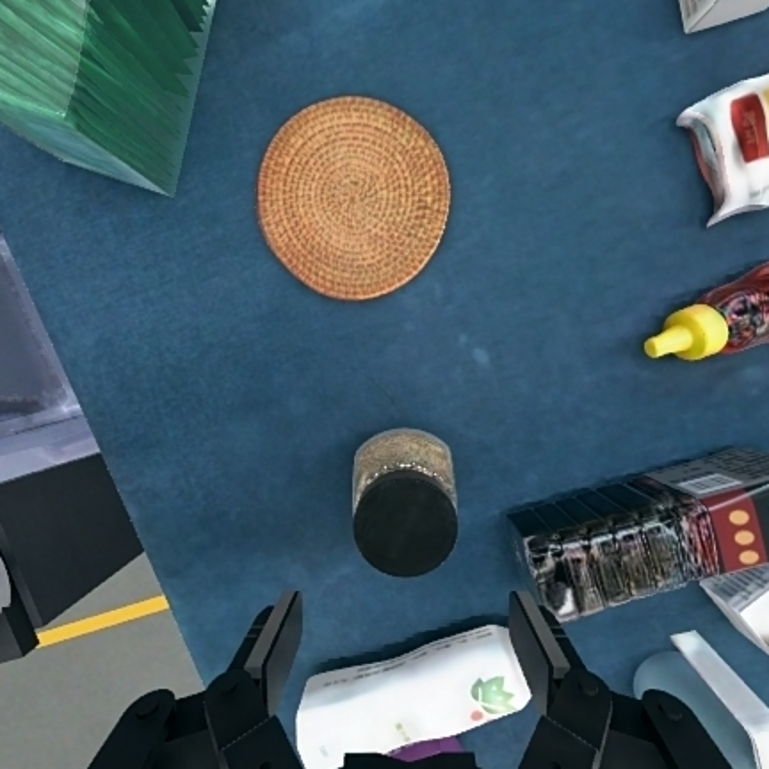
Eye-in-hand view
From where the picture was taken, the spot at (x=679, y=426) is about 30 cm away.
Lining my fingers up with the round woven coaster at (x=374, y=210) takes a sideways move of 2 cm to the left.
The spot at (x=497, y=394) is located 19 cm from the end effector's fingertips.
In the photo, the spot at (x=679, y=426) is found to the right of the gripper.
The gripper's remaining advance to be level with the round woven coaster is 16 cm.
Measured from the fingertips, the spot at (x=720, y=527) is 24 cm away.
